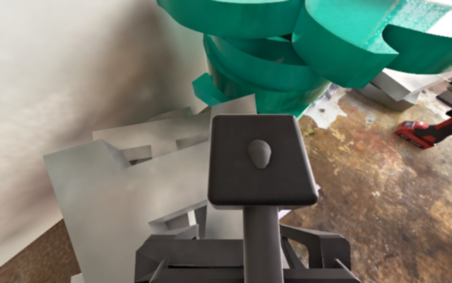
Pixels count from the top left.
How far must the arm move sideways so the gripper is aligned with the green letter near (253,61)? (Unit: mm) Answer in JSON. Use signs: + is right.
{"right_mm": 32}
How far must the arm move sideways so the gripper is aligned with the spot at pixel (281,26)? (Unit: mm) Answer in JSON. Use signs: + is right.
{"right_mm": 79}
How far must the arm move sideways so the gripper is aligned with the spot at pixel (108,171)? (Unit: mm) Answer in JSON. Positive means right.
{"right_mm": -171}
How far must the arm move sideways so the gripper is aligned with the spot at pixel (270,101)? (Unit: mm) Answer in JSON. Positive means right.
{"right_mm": 72}
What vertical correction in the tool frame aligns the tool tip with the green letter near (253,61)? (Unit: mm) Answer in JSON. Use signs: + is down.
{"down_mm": -233}
